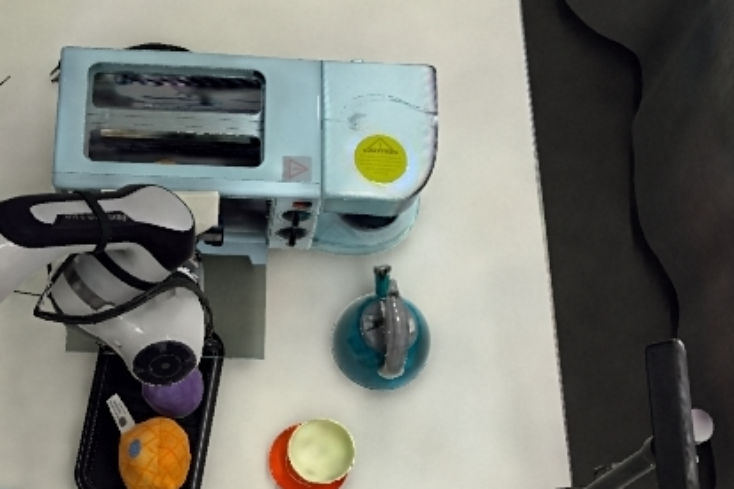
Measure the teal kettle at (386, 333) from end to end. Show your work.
True size ≈ 12.4 cm
Edge pixels: (353, 381), (410, 301)
Size in the image = √((410 − 353)² + (381 − 301)²) = 98 px
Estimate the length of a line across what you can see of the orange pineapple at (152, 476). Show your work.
True size ≈ 7.6 cm
Edge pixels: (124, 482), (187, 470)
Size in the image = √((187 − 124)² + (482 − 470)²) = 64 px
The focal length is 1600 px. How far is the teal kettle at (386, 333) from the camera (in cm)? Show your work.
Depth = focal length × true size ÷ size in the image = 1600 × 12.4 ÷ 98 = 202.4 cm
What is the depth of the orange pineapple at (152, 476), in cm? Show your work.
Depth = focal length × true size ÷ size in the image = 1600 × 7.6 ÷ 64 = 190.0 cm
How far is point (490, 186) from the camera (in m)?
2.13
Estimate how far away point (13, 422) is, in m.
1.97
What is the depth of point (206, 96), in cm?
199.7
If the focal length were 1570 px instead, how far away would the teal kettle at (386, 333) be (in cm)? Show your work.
Depth = focal length × true size ÷ size in the image = 1570 × 12.4 ÷ 98 = 198.7 cm
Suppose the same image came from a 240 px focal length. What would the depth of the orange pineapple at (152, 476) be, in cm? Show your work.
Depth = focal length × true size ÷ size in the image = 240 × 7.6 ÷ 64 = 28.5 cm
